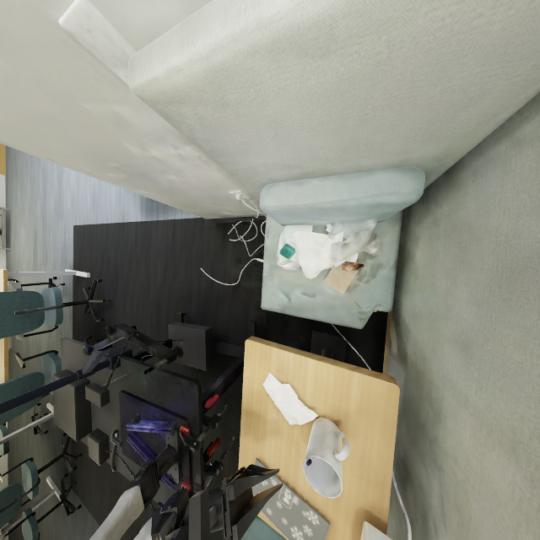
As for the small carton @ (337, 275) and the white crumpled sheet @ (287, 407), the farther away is the small carton.
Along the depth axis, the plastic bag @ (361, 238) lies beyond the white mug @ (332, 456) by 21.2 centimetres.
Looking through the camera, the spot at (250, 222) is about 144.3 centimetres away.
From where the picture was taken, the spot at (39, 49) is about 30.0 centimetres away.
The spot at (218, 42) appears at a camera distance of 21.6 centimetres.
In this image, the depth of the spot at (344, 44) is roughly 20.9 centimetres.
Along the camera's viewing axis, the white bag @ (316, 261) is 71.0 centimetres out.
